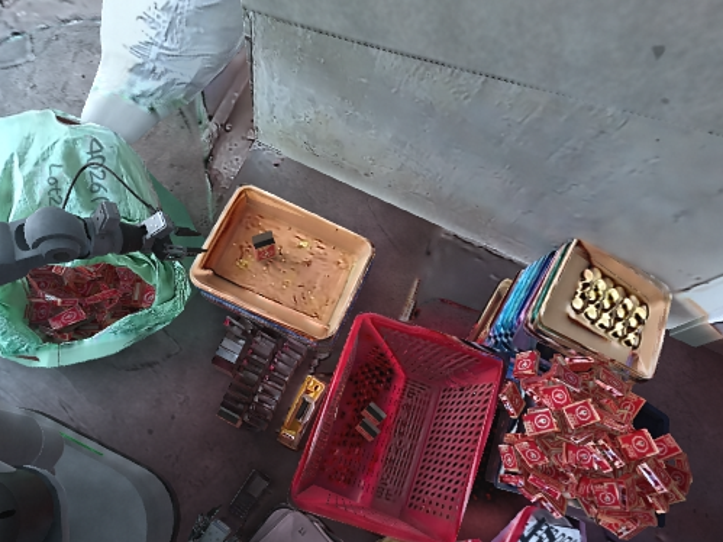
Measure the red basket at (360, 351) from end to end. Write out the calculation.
Physical span ~ 54.6 cm
Opposite edges: (367, 530), (429, 328)
Span in the image = sqrt((429 - 367)**2 + (530 - 328)**2) = 211 px
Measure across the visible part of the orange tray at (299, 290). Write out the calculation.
Physical span ~ 43.1 cm
Opposite edges: (213, 228), (353, 296)
Span in the image = sqrt((353 - 213)**2 + (296 - 228)**2) = 156 px
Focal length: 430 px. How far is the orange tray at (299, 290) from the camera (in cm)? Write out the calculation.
Depth = focal length * physical span / span in the image = 430 * 43.1 / 156 = 118.8 cm
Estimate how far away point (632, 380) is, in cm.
126.6
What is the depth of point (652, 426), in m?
1.30
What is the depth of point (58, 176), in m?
1.05
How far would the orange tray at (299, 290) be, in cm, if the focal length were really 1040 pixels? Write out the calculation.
Depth = focal length * physical span / span in the image = 1040 * 43.1 / 156 = 287.3 cm
